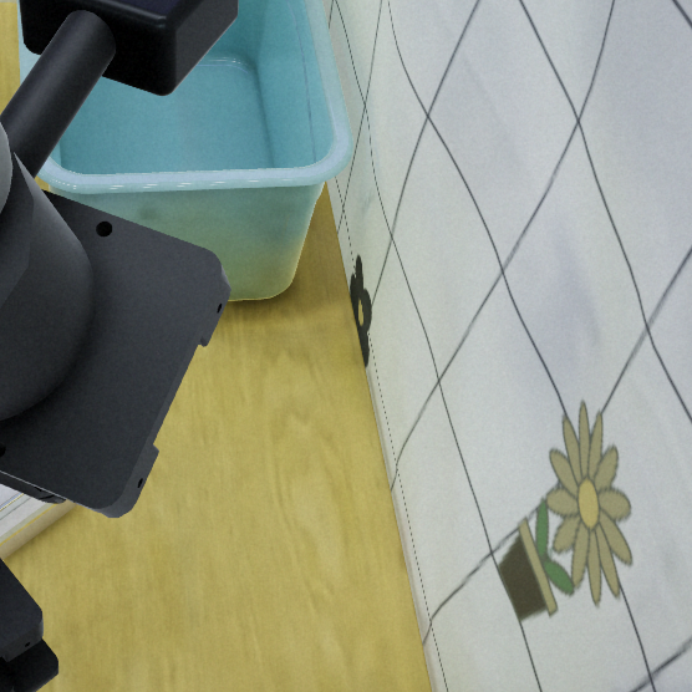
In this image, which is closer: the spot at pixel 158,306 or the spot at pixel 203,172?
Answer: That would be the spot at pixel 158,306.
In this image, which is closer: the spot at pixel 330,336 or the spot at pixel 102,278?
Answer: That would be the spot at pixel 102,278.
In this image, which is closer: the spot at pixel 286,378 or the spot at pixel 31,388?
Answer: That would be the spot at pixel 31,388.
how far away is the spot at pixel 100,550 from the camera in this shot
Give it in cm.
Answer: It's about 84.1 cm away.
